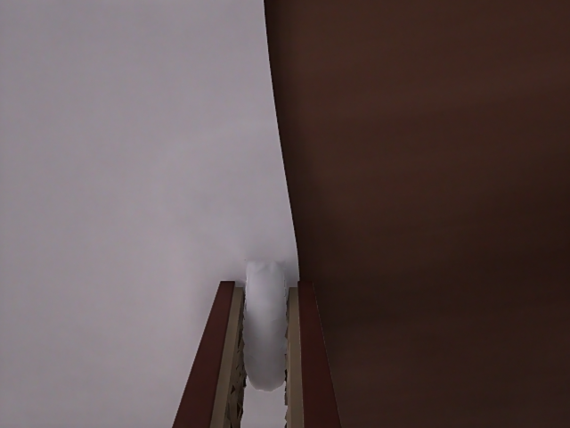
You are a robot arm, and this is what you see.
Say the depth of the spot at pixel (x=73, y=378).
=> 12 cm
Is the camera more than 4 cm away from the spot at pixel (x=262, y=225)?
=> Yes
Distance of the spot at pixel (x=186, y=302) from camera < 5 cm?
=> No
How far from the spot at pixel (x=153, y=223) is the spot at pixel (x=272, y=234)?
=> 3 cm
